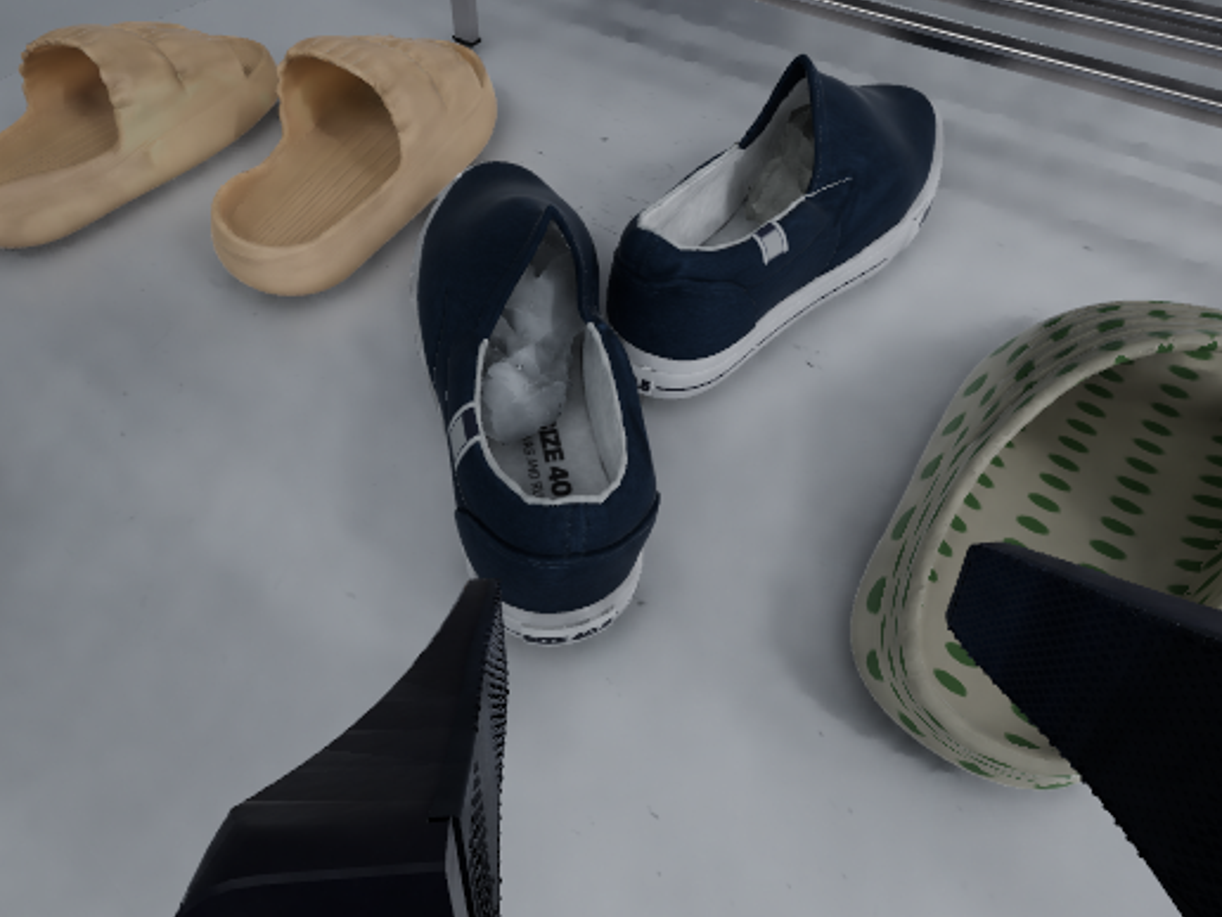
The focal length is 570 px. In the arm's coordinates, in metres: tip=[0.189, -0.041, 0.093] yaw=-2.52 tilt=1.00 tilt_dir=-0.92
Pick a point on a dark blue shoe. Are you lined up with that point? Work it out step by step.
Dark blue shoe: pixel (574, 550)
Going straight down, the gripper lands at: (658, 698)
Gap right in the picture: about -0.028 m
Gap up in the picture: about 0.029 m
Picture right, in the arm's axes = (cos(yaw), sin(yaw)) = (cos(-2.52), sin(-2.52)) = (-0.813, -0.582)
Picture up, in the arm's axes = (-sin(yaw), cos(yaw)) = (0.582, -0.813)
Move = gap right * picture right + gap up * picture up = -0.028 * (-0.813, -0.582) + 0.029 * (0.582, -0.813) = (0.040, -0.007) m
Goal = tip + move = (0.189, -0.041) + (0.040, -0.007) = (0.229, -0.048) m
Length of the move = sqrt(0.040^2 + (-0.007)^2) = 0.041 m
Lined up (within 0.02 m)? 0.041 >= 0.02, so no
